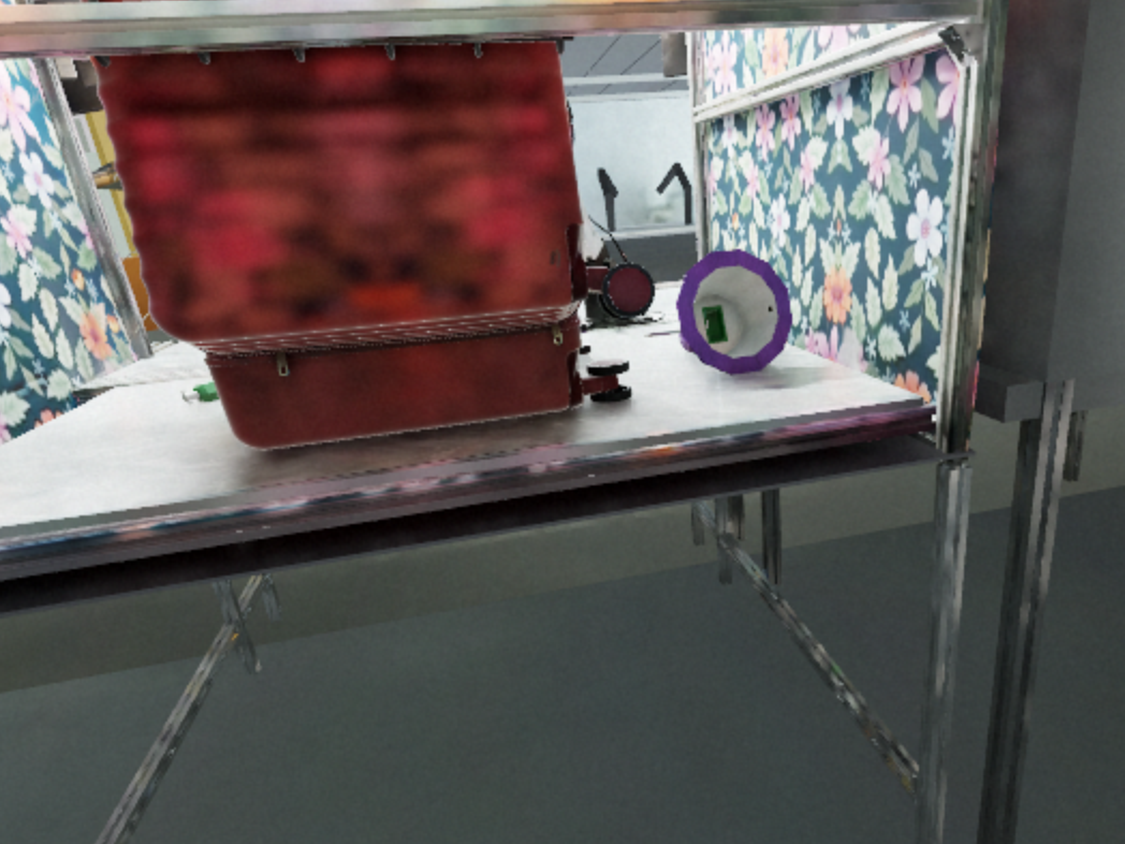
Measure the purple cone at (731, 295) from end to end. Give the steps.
Actual span ≈ 16.8 cm
Edges: (725, 251), (743, 373)
Span in the image = √((743 − 725)² + (373 − 251)²) = 123 px
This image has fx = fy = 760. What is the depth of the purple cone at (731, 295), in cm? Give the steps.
Depth = focal length × actual span ÷ span in the image = 760 × 16.8 ÷ 123 = 103.8 cm
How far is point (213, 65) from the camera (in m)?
0.643
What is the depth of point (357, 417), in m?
0.848
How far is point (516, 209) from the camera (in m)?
0.718
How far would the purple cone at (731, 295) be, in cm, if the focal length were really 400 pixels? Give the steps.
Depth = focal length × actual span ÷ span in the image = 400 × 16.8 ÷ 123 = 54.6 cm
